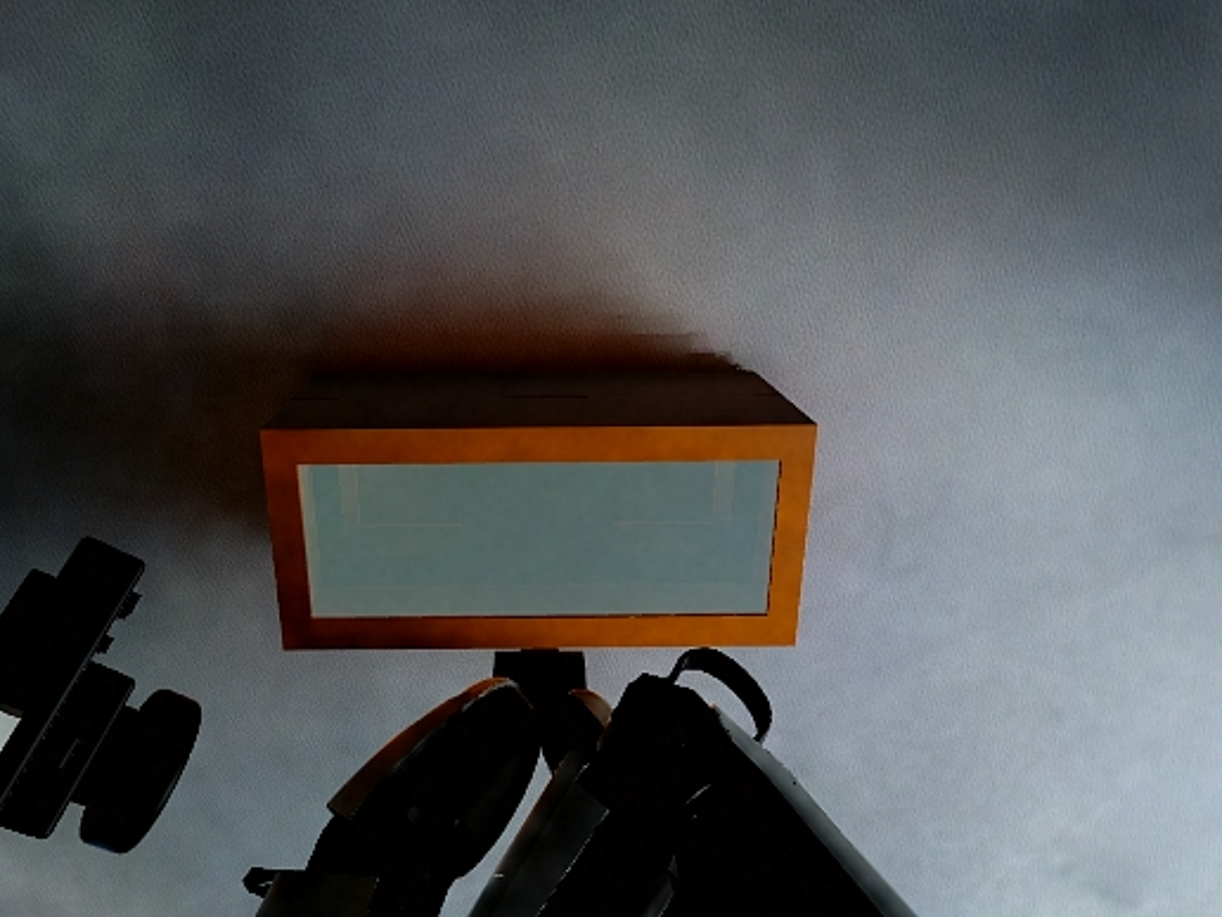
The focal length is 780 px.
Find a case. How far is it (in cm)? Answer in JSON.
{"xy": [669, 520], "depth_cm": 19.2}
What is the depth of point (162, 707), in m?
0.09
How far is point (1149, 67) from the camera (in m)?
0.21
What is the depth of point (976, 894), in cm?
29.3
